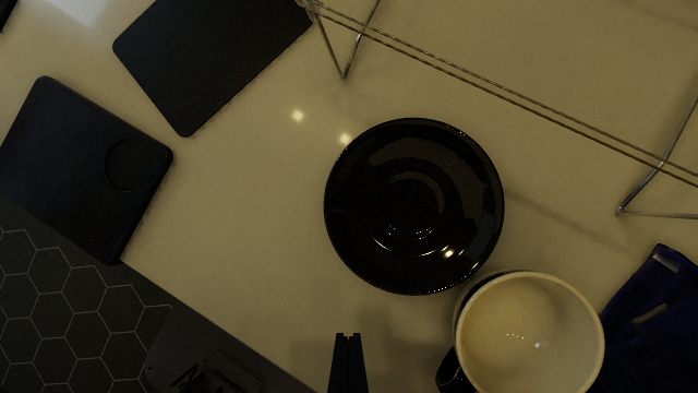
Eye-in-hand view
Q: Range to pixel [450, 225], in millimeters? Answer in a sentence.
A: Its depth is about 273 mm.
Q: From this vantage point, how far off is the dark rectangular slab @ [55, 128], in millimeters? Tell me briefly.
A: Roughly 341 mm from the viewpoint.
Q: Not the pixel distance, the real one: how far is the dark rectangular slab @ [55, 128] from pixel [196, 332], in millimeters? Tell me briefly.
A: Best guess: 718 mm.
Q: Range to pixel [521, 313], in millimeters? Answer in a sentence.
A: It's about 275 mm away.
